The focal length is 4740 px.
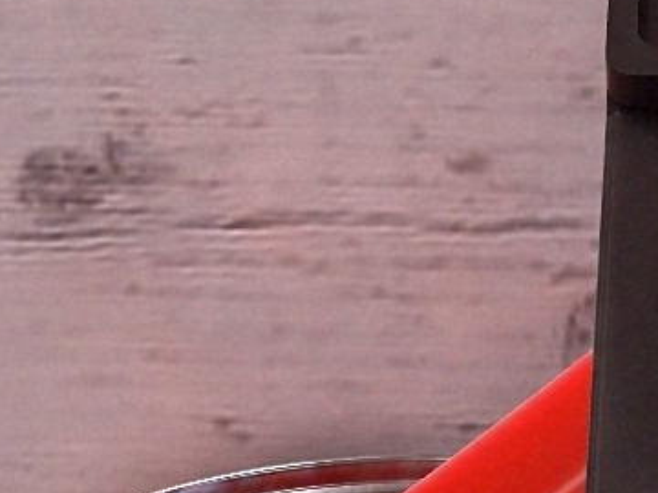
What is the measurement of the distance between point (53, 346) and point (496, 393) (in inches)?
2.51

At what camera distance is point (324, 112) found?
2.163ft

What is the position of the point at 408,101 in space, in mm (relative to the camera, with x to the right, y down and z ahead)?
(11, -20, 657)

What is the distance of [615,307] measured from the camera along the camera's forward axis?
18.38 inches

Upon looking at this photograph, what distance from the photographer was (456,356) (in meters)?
0.665

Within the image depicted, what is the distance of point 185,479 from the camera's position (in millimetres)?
677

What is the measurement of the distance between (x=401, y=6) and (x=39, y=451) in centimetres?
8.5

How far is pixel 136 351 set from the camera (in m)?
0.673

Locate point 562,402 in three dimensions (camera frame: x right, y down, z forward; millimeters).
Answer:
(30, 20, 616)

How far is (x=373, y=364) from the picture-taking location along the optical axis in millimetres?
668

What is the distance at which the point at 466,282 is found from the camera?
66.2cm

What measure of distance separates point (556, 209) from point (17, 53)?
3.10 inches

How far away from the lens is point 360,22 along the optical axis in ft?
2.149

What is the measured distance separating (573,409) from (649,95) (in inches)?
5.55

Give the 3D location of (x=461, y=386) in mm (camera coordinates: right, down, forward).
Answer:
(19, 20, 666)

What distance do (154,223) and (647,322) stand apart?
0.689ft

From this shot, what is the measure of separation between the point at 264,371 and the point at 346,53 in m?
0.048

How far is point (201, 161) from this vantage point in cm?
66.4
